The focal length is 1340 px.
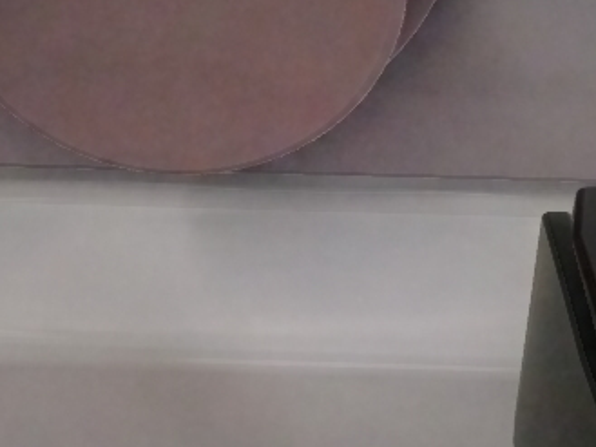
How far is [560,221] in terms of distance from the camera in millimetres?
86

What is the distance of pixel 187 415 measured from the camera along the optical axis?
0.148 metres

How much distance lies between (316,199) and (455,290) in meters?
0.018

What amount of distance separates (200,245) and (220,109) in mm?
35

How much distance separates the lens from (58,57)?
0.111 meters

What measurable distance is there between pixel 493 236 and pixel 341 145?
0.021m

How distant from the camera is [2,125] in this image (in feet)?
0.459

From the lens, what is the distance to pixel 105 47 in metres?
0.111

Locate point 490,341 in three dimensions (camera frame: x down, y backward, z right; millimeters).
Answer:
(12, -143, 20)

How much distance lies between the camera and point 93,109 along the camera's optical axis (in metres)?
0.115

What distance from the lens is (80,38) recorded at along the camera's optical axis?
110 millimetres

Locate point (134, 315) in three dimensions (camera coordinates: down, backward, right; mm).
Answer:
(10, -143, -17)

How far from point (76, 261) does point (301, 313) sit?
0.025m

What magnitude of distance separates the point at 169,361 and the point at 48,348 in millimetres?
13

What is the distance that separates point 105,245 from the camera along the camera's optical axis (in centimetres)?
14.7

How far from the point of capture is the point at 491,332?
0.143 m

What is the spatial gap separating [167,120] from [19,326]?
0.038 meters

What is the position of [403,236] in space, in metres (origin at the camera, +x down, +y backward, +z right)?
(0.001, -0.148, 0.012)
